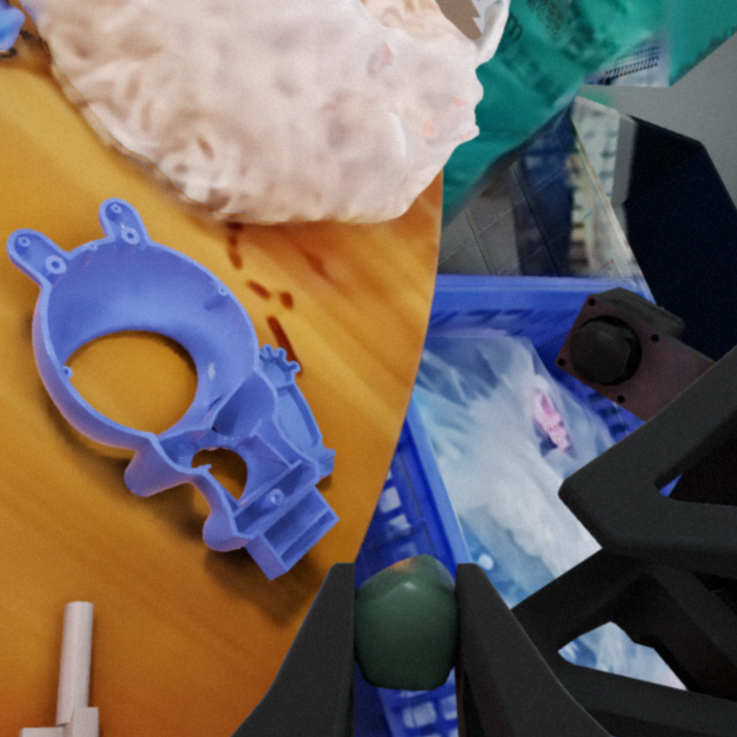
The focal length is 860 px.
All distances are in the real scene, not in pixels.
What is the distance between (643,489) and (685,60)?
1042mm

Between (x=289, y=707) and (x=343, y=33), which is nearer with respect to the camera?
(x=289, y=707)

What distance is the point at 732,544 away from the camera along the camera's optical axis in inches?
5.22

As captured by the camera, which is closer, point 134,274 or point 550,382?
point 134,274

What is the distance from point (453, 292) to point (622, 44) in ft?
1.054

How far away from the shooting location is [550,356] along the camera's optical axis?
1403 millimetres

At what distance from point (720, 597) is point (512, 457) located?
2.667 feet

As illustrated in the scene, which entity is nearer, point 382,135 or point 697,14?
point 382,135

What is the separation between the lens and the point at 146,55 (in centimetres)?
25.6

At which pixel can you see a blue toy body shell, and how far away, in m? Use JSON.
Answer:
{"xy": [227, 391], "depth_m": 0.242}

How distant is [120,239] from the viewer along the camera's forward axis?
0.230 meters

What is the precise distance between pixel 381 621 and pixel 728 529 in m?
0.058

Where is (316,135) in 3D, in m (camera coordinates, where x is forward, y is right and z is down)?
(0.282, -0.017, -0.076)

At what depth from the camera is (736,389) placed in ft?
0.545

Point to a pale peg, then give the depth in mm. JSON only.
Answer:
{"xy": [67, 735], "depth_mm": 183}

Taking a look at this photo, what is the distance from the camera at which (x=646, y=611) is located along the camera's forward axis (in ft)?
0.645

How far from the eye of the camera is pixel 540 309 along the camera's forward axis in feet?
3.912

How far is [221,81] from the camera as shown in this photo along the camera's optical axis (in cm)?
26.3

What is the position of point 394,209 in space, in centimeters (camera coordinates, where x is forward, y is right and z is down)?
(32.0, 1.0, -5.9)
